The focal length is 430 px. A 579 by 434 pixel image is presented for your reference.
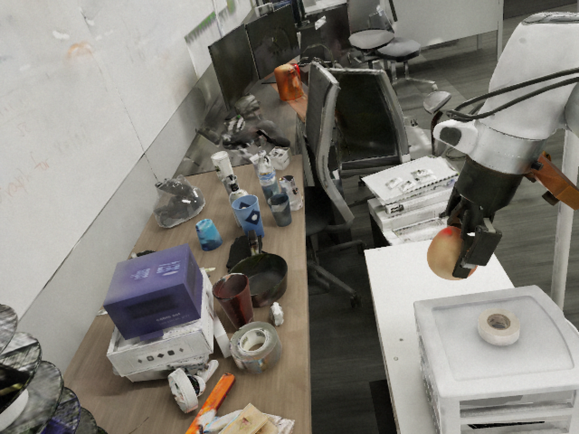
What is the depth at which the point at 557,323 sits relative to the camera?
61.8cm

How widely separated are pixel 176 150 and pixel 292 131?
1.933 ft

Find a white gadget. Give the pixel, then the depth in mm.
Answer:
[180, 383], 889 mm

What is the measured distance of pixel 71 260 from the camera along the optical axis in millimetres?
1242

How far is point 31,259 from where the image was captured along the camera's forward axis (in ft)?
3.570

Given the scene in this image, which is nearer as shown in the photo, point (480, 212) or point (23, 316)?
point (480, 212)

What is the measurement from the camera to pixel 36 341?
69.8 cm

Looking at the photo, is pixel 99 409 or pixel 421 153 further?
pixel 421 153

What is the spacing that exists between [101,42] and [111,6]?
0.237m

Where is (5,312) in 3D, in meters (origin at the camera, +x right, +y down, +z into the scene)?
(-0.440, 0.148, 0.671)

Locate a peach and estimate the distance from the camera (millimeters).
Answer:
(444, 265), 637 millimeters

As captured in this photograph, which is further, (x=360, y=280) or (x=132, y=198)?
(x=360, y=280)

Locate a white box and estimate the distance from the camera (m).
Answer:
(125, 359), 0.937 m

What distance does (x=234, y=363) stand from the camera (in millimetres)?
1010

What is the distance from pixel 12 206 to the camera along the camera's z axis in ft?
3.468

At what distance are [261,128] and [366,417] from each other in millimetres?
1407

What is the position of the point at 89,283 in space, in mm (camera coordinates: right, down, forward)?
(-602, 200, 1301)

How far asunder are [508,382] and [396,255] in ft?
1.757

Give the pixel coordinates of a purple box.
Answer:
[175,289]

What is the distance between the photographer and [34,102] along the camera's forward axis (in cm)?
120.2

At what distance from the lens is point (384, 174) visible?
1890 millimetres
